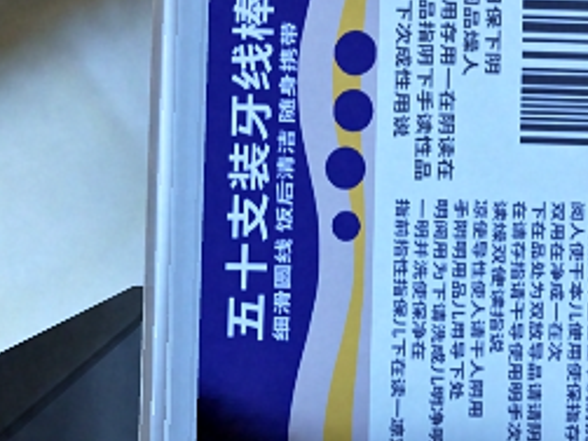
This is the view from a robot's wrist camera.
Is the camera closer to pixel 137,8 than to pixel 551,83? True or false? false
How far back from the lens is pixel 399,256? 85 mm
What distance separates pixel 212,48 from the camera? 87 mm
